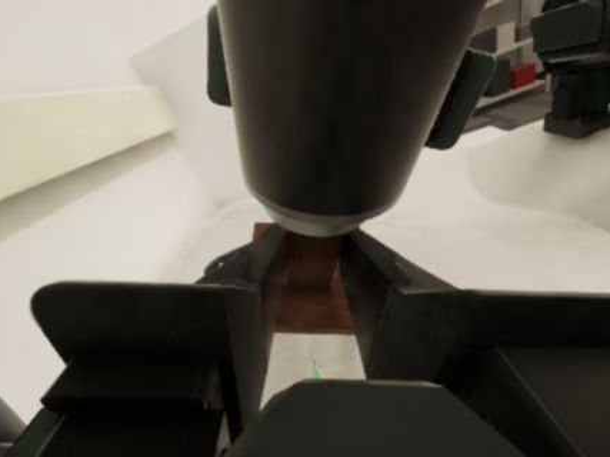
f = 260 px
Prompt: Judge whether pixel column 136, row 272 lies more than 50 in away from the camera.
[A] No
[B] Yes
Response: [A] No

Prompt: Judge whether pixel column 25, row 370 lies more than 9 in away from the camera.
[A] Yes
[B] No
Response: [A] Yes

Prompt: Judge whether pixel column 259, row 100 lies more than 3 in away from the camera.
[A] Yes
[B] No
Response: [B] No

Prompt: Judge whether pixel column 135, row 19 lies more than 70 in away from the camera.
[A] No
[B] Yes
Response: [A] No

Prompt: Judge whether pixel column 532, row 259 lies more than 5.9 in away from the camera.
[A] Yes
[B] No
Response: [A] Yes

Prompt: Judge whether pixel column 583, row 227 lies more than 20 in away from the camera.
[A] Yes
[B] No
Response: [B] No

